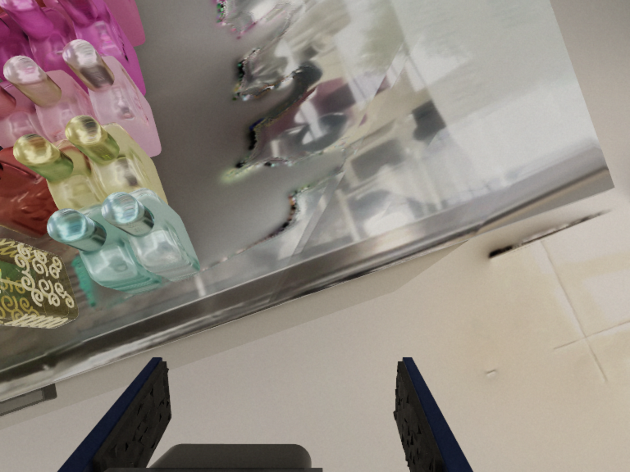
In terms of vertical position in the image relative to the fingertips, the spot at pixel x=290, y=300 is further up.
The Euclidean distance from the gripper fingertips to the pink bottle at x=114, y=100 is 26.1 centimeters.
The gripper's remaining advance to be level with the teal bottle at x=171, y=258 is 13.9 centimeters.
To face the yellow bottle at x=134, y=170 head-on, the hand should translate 12.0 centimeters to the left and 7.2 centimeters up.
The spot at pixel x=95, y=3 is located 34.3 centimeters from the end effector's fingertips.
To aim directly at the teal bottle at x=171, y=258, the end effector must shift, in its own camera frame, up.
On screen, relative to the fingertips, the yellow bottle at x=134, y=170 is higher.
